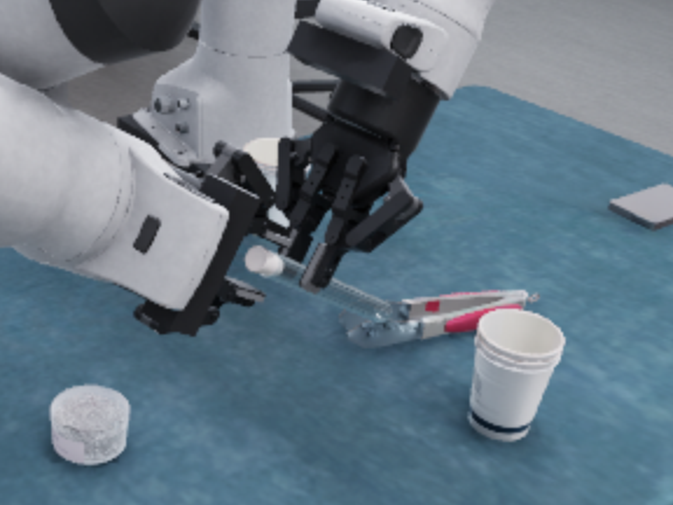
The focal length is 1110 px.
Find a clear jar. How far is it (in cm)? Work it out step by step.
Position in the image: (80, 447)
Endpoints: (53, 445), (125, 443)
Apparent size = √((125 − 53)² + (445 − 443)²) = 72 px
True size ≈ 5.6 cm
Depth = focal length × true size ÷ apparent size = 1110 × 5.6 ÷ 72 = 86.3 cm
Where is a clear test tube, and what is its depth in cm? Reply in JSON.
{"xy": [361, 300], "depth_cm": 92.4}
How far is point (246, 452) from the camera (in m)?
0.916
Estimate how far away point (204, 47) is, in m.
1.310
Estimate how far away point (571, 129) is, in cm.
161.6
